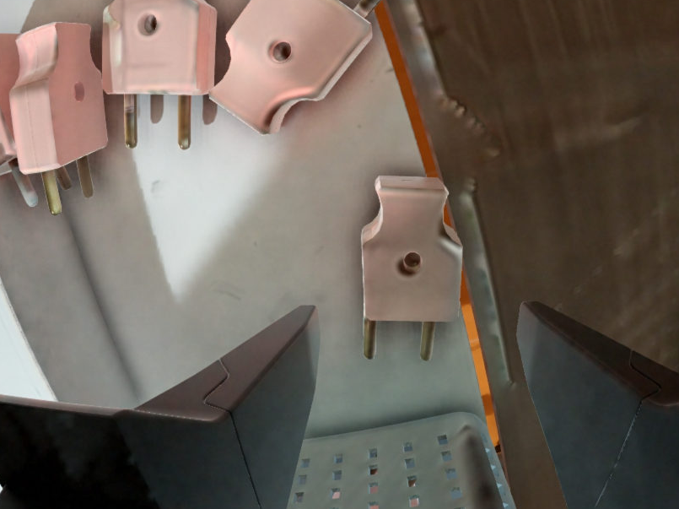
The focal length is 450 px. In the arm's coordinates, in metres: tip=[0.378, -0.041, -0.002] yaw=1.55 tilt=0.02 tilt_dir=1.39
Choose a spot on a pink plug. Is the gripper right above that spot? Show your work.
Pink plug: at (395, 259)
Where the gripper would land: (412, 281)
Gap right in the picture ≈ -0.005 m
Gap up in the picture ≈ 0.007 m
Picture right, in the arm's axes = (cos(yaw), sin(yaw)) = (cos(1.55), sin(1.55)) = (0.021, 1.000)
Picture up, in the arm's axes = (-sin(yaw), cos(yaw)) = (-1.000, 0.021)
Move = gap right × picture right + gap up × picture up = -0.005 × (0.021, 1.000) + 0.007 × (-1.000, 0.021) = (-0.007, -0.005) m
Goal = tip + move = (0.378, -0.041) + (-0.007, -0.005) = (0.371, -0.046) m
Length of the move = √((-0.007)² + (-0.005)²) = 0.009 m
Lined up (within 0.02 m)? 0.009 < 0.02, so yes
